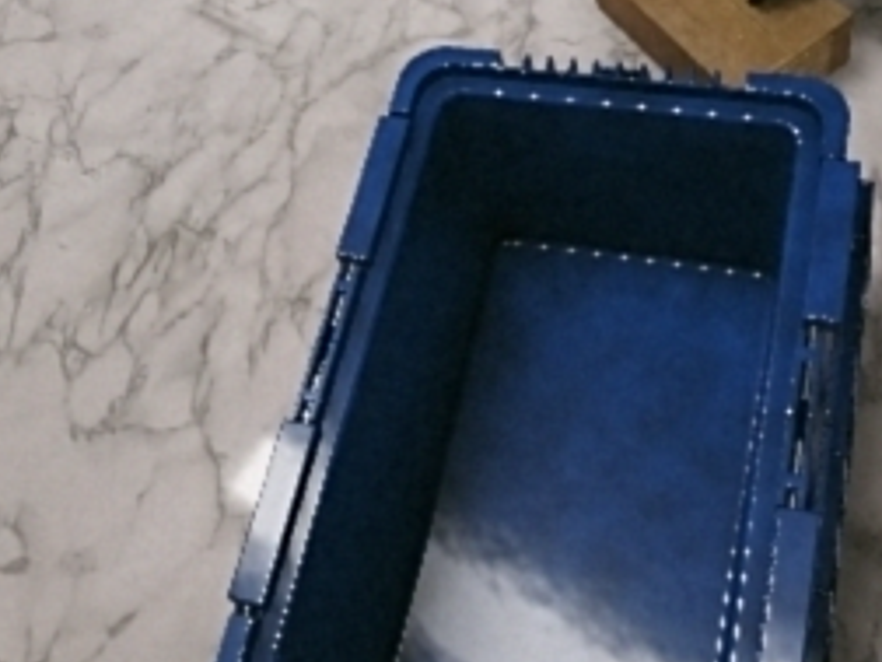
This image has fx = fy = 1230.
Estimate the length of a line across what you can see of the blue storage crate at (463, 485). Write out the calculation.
Physical size: about 21.3 cm
Opposite edges: (301, 387), (850, 485)
Apparent size = sqrt((850 - 301)^2 + (485 - 387)^2) = 558 px
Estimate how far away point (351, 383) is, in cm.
49.9
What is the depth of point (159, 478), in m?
0.645
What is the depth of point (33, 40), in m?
0.815
